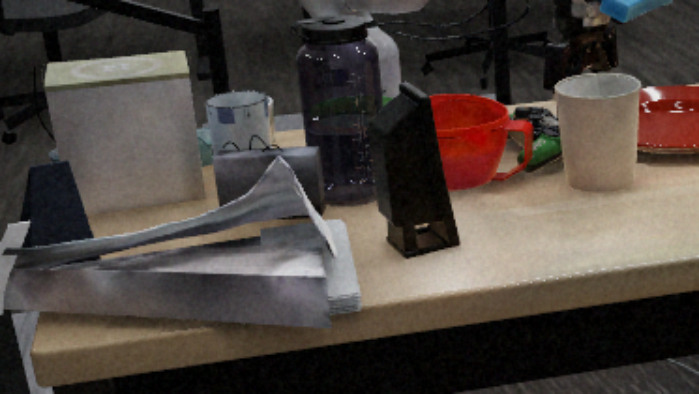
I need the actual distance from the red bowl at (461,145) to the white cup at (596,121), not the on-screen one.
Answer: 0.16 metres.
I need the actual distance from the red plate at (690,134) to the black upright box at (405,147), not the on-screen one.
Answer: 0.49 metres.
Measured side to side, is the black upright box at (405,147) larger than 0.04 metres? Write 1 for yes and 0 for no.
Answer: 1
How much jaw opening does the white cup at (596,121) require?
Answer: 0.09 metres.
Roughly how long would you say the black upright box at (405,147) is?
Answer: 0.16 metres.
